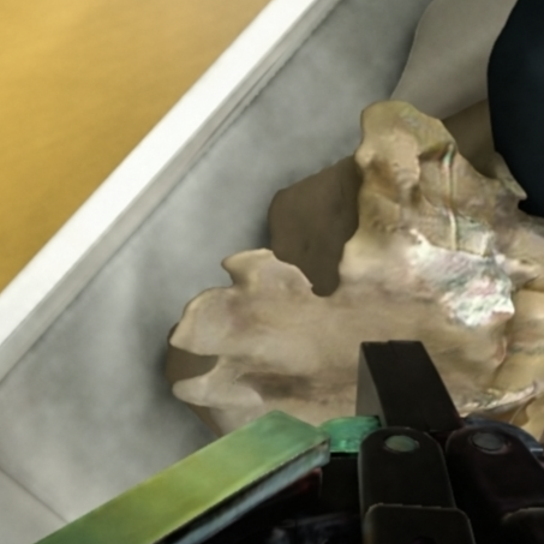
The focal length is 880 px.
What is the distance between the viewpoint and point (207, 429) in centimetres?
33.0

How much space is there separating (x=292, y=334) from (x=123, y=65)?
0.15m

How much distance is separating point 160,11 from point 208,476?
0.27 metres

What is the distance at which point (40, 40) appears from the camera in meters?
0.33

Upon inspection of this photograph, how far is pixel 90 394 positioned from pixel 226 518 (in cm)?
22.1

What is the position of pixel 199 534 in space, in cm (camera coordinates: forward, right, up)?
(10.3, -0.9, -3.1)

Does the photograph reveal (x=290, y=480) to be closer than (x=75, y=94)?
Yes

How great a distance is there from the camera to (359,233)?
0.23 m

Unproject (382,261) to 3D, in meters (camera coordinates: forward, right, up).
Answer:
(0.226, 0.028, 0.003)

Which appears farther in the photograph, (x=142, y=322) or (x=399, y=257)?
(x=142, y=322)

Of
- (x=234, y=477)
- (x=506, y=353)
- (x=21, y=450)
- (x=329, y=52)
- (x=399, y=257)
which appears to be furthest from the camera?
(x=329, y=52)

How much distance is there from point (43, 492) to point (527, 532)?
0.24 metres

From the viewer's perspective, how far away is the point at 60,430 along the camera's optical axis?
12.40 inches

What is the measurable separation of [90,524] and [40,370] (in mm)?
224

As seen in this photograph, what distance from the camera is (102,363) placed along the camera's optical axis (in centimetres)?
32.1

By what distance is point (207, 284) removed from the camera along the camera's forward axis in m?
0.33

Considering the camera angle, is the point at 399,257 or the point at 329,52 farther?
the point at 329,52

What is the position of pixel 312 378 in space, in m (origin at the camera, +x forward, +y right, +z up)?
(0.237, 0.011, -0.029)

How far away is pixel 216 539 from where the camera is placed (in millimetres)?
106

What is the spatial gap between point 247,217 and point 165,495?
0.24 m

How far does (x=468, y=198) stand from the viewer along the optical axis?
0.24m

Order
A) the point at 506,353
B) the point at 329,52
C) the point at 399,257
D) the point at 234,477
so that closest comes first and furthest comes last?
1. the point at 234,477
2. the point at 399,257
3. the point at 506,353
4. the point at 329,52

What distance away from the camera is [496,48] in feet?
0.75
